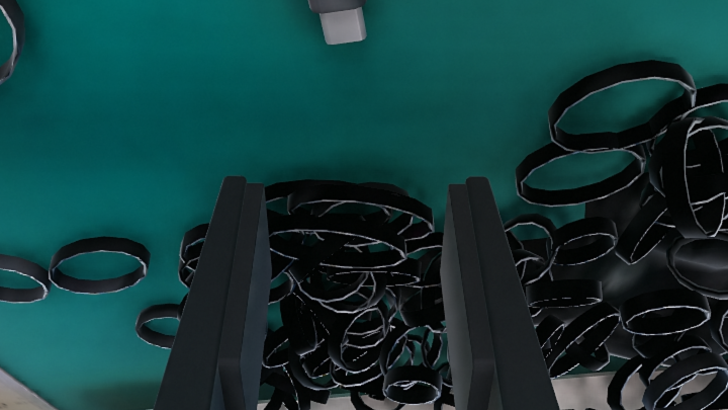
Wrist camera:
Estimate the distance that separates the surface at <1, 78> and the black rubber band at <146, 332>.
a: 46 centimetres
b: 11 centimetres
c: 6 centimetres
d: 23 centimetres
b
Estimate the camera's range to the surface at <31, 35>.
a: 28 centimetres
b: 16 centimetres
b
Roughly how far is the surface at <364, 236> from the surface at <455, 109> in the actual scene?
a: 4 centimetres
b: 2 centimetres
a
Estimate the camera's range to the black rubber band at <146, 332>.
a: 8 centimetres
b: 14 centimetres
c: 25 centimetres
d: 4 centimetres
c
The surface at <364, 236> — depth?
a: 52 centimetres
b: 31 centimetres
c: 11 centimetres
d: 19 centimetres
d
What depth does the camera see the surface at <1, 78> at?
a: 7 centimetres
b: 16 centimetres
b
